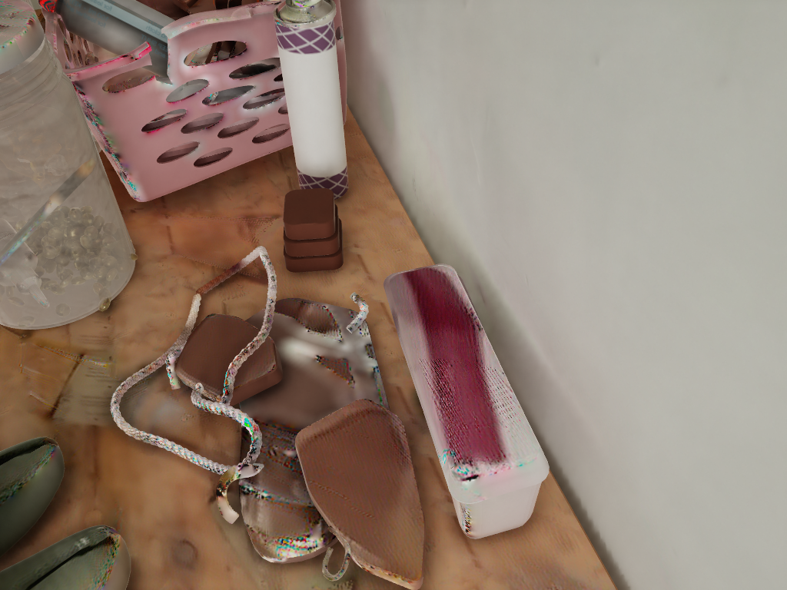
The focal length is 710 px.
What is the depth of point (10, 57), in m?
0.429
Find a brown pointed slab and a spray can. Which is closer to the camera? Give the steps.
Brown pointed slab: pixel (358, 463), depth ≈ 42.7 cm
Spray can: pixel (318, 152), depth ≈ 60.9 cm
Depths: 42.7 < 60.9
Closer: brown pointed slab
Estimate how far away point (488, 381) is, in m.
0.411
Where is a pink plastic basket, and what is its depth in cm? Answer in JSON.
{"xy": [134, 107], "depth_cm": 56.8}
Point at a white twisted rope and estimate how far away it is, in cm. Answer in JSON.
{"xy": [174, 353], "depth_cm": 49.0}
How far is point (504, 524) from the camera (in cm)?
40.2
